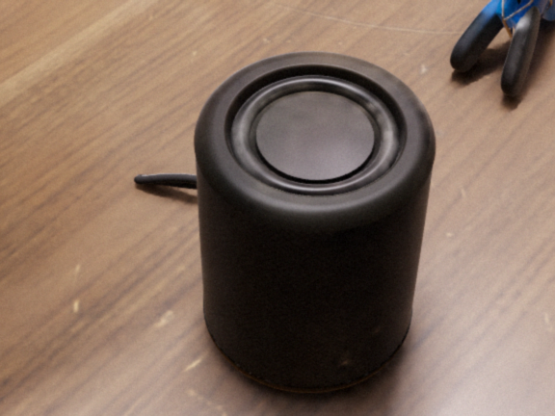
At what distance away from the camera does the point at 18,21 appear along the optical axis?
0.614 metres

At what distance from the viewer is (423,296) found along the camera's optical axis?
1.689 ft

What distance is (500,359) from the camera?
1.627 feet

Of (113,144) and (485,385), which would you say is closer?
(485,385)

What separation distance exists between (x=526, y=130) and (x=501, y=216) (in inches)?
2.03

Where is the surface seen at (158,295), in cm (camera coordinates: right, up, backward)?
(-4.6, -3.4, -51.4)

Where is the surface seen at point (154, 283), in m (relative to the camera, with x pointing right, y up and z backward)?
(-0.048, -0.030, -0.518)

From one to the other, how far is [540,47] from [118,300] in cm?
23.4

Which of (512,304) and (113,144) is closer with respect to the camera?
(512,304)

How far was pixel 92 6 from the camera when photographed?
0.622m

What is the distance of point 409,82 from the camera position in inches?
23.27

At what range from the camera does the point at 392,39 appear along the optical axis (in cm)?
60.9

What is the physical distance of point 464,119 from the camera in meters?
0.576

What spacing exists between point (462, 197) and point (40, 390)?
189mm

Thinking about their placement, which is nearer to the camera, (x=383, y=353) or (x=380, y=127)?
(x=380, y=127)

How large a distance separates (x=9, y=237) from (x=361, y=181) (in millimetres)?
177

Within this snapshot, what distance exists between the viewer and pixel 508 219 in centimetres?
54.0
